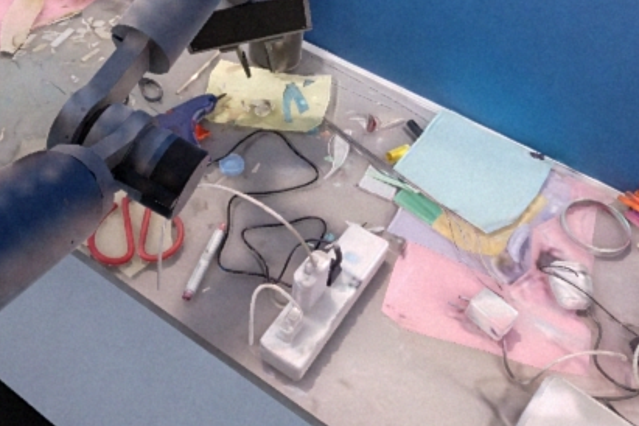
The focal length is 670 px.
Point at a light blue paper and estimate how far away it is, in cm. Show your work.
Position in the image: (451, 153)
Edge pixels: (423, 133), (528, 203)
Span in pixels = sqrt((528 - 423)**2 + (203 - 133)**2) = 126 px
Actual span ~ 17.2 cm
Distance from the camera = focal length * actual span / span in pixels = 670 * 17.2 / 126 = 91.5 cm
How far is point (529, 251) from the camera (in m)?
0.844
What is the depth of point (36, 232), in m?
0.358
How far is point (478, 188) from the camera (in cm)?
89.6
